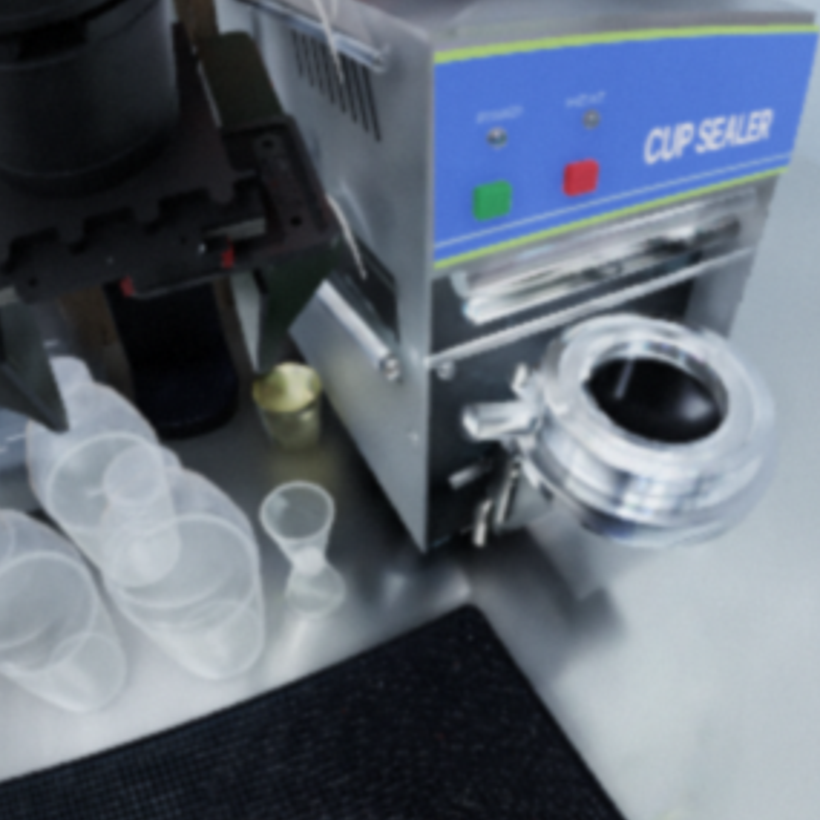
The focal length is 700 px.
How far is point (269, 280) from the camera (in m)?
0.201
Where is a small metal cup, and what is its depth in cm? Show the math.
Pixel: (294, 427)
Edges: (287, 363), (287, 454)
Apparent size = 454 − 363 = 91 px
Real size ≈ 7.8 cm
Distance from the camera = focal length × real size ÷ apparent size = 700 × 7.8 ÷ 91 = 60.0 cm
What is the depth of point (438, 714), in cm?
41.1
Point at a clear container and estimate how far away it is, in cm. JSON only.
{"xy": [165, 539], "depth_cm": 33.7}
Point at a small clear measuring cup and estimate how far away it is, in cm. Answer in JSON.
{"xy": [303, 533], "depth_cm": 46.4}
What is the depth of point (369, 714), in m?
0.414
